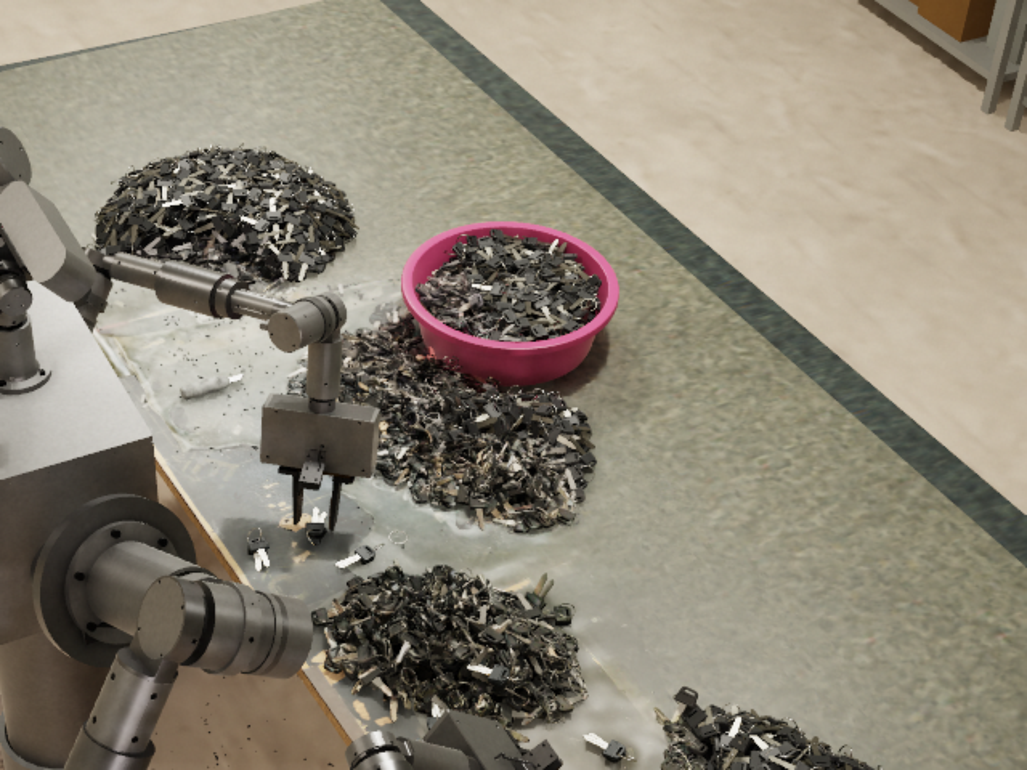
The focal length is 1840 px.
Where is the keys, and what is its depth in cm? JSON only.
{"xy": [211, 188], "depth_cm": 300.2}
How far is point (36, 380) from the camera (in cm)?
182.0
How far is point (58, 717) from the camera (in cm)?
206.5
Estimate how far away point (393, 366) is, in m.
2.71
